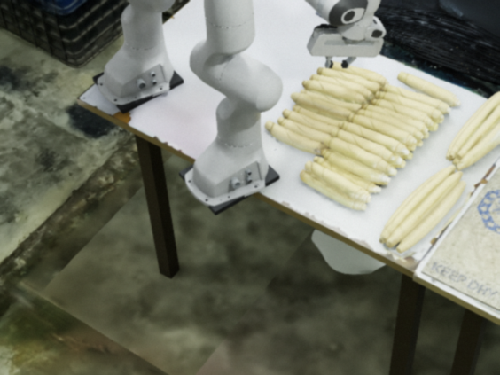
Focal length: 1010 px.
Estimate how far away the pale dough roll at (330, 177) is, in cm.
269.8
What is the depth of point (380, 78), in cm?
277.1
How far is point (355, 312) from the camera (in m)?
3.381
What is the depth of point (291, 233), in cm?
361.1
